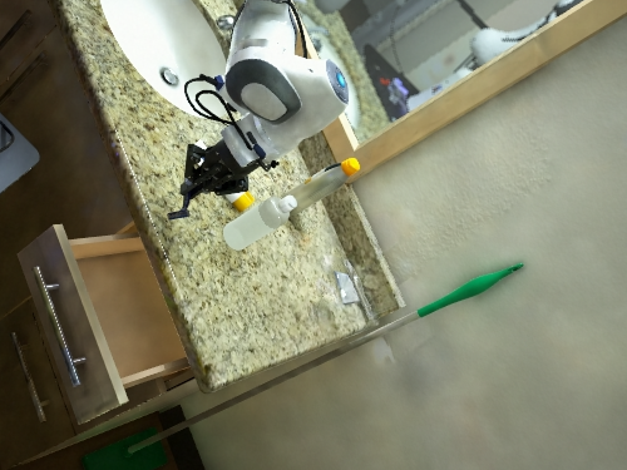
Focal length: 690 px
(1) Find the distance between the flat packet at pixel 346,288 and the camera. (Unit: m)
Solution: 1.5
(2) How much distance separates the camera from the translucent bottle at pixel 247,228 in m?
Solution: 1.3
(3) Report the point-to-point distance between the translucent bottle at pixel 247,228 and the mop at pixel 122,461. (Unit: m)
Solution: 0.9
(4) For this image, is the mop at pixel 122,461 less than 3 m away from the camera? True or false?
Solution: true
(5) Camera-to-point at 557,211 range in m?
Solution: 1.4
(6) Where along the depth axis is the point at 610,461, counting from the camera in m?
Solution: 1.3
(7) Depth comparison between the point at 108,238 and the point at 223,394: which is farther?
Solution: point at 223,394
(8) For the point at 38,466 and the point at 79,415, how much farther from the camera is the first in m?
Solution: 0.6
